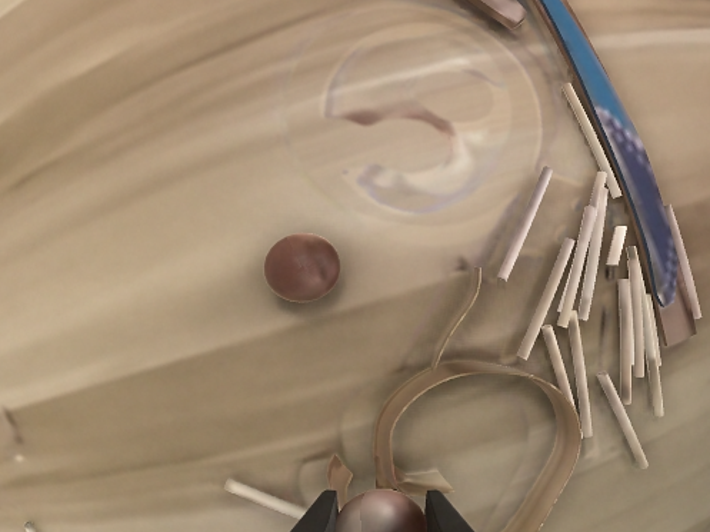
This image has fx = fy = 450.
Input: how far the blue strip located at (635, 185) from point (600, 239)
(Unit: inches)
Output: 1.1in
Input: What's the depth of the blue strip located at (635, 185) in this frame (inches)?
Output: 5.9in
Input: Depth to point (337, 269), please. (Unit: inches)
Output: 5.9in
